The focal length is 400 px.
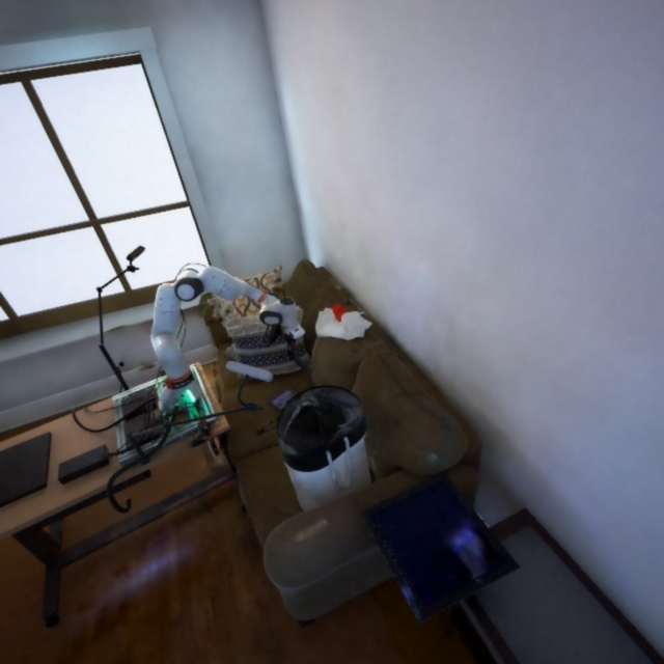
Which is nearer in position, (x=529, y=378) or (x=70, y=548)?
(x=529, y=378)

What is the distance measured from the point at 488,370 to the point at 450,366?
0.843 ft

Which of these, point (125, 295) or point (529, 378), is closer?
point (529, 378)

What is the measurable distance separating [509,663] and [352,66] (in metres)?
2.213

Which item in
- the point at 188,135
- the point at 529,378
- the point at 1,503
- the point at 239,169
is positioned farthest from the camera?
the point at 239,169

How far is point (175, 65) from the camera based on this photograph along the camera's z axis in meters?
2.411

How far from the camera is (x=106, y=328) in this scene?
309.1cm

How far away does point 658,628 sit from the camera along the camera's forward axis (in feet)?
3.775

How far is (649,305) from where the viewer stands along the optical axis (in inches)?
34.19

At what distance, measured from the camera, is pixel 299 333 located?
1.919 meters

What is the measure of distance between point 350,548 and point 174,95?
2.708 m

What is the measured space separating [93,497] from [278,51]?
2.654 m

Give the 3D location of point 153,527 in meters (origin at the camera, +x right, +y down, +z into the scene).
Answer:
(-1.053, 1.151, 2.331)

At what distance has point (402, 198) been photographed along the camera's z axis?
65.46 inches

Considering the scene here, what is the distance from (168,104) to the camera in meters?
2.480

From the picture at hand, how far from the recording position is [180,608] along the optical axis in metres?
1.965

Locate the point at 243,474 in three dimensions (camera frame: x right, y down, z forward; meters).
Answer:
(-0.444, 0.714, 1.983)
